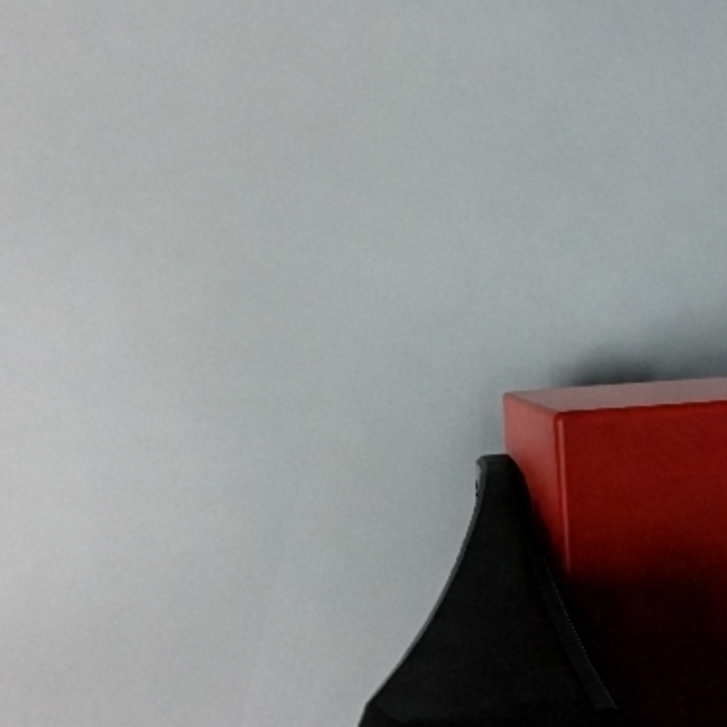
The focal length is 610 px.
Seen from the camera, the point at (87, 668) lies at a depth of 6.1 in.
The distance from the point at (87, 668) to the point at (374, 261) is 4.5 in.
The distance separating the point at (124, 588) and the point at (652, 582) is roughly 4.8 in.
